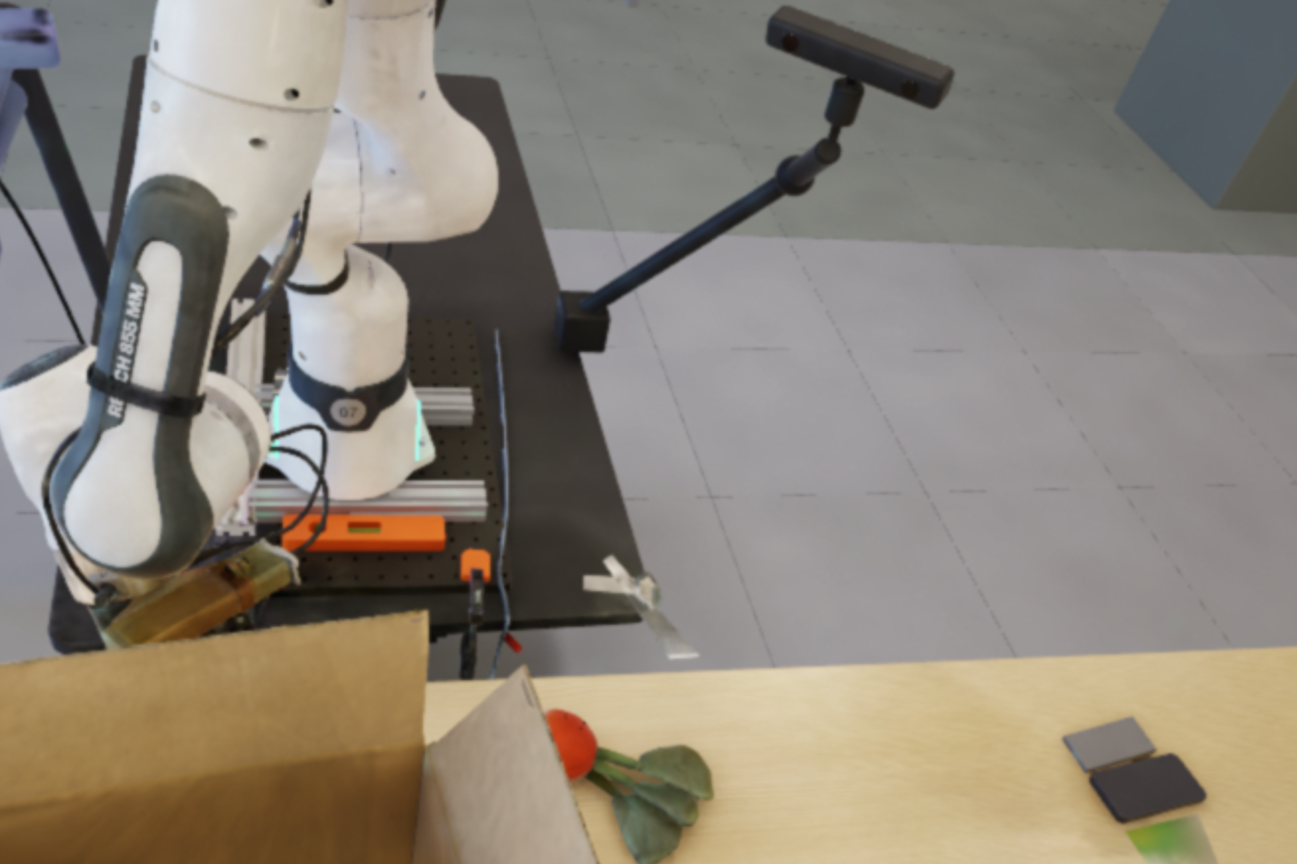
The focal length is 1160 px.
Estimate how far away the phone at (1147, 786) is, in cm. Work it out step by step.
Physical size ≈ 6.2 cm
Endpoints: (1140, 761), (1155, 816)
Apparent size = √((1155 − 1140)² + (816 − 761)²) = 57 px
Distance = focal length × physical size ÷ apparent size = 1160 × 6.2 ÷ 57 = 126.2 cm
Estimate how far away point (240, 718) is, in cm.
74.1
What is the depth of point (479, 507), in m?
1.24
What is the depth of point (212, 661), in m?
0.72
